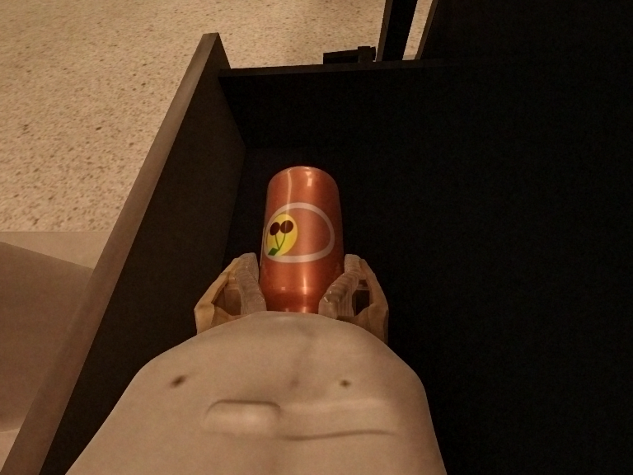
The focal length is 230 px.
3D dist the point at (323, 175) to the point at (473, 31) - 9.3 inches
camera-to-point at (473, 31) distance - 9.4 inches
farther item, the point at (323, 175) vs the point at (255, 110) - the point at (255, 110)
distant one of the point at (107, 43), the point at (597, 379) - the point at (107, 43)
which nearer the point at (83, 386) vs the point at (180, 279) - the point at (83, 386)
